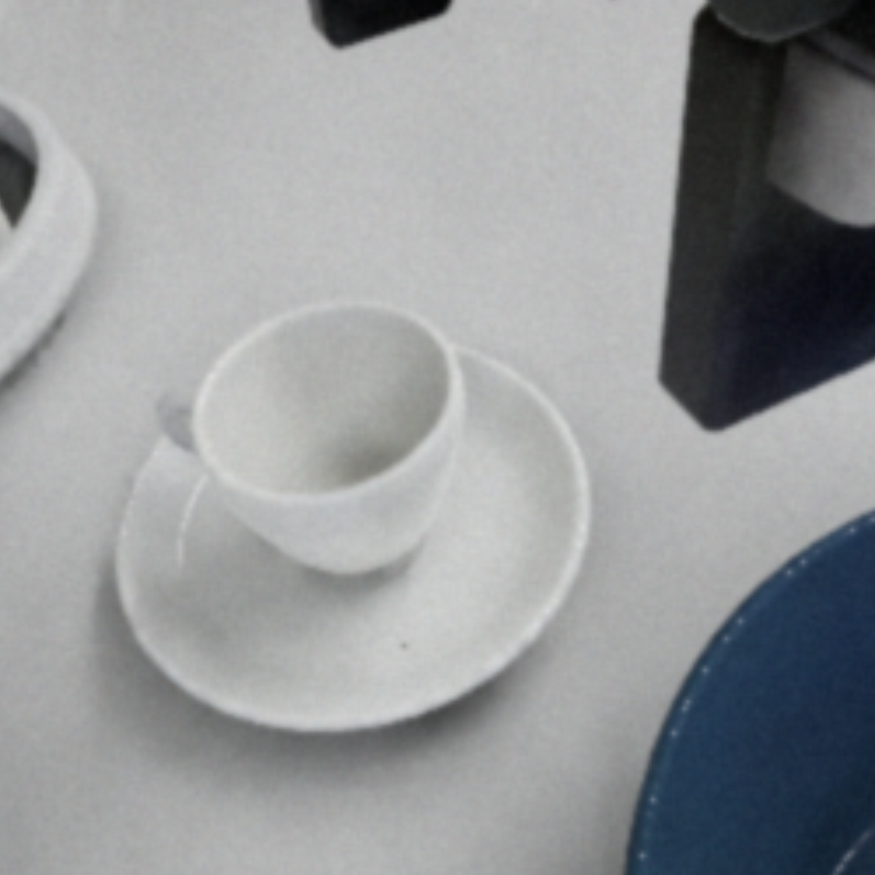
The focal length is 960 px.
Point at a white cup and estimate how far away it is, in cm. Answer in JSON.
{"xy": [351, 421], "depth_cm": 25.9}
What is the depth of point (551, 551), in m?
0.231
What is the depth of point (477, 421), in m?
0.269
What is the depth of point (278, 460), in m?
0.252
